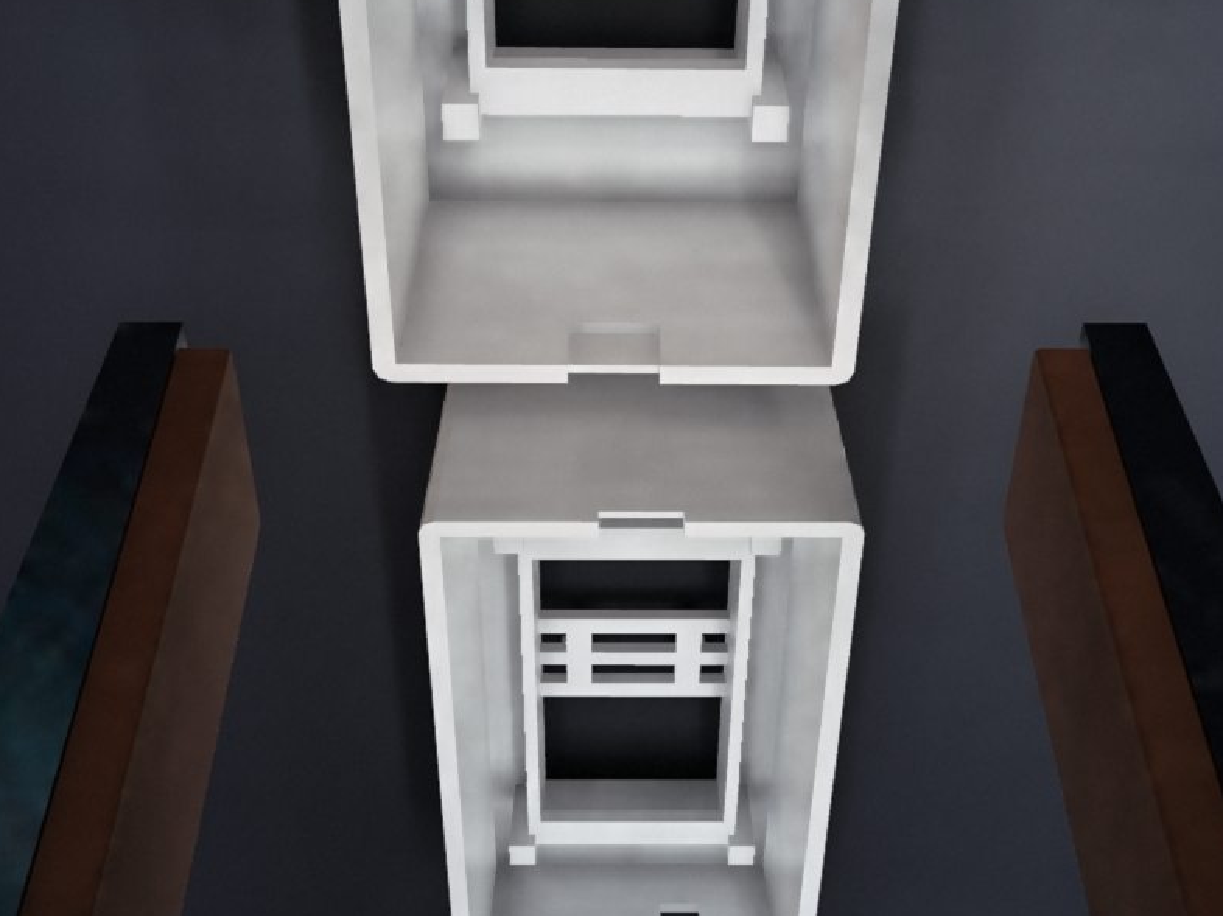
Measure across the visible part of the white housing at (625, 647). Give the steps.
Actual span: about 3.6 cm
Opposite edges: (427, 647), (849, 647)
Span in the image = 849 - 427 = 422 px
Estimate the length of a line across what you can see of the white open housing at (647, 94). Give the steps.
Actual span: about 3.6 cm
Opposite edges: (348, 94), (886, 94)
Span in the image = 886 - 348 = 538 px
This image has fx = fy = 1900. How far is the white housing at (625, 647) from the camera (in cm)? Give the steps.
Distance = focal length * actual span / span in the image = 1900 * 3.6 / 422 = 16.2 cm
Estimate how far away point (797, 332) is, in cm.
14.6
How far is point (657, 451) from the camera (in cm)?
16.0
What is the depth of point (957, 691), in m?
0.202
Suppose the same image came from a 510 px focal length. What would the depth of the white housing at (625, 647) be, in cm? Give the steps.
Distance = focal length * actual span / span in the image = 510 * 3.6 / 422 = 4.4 cm
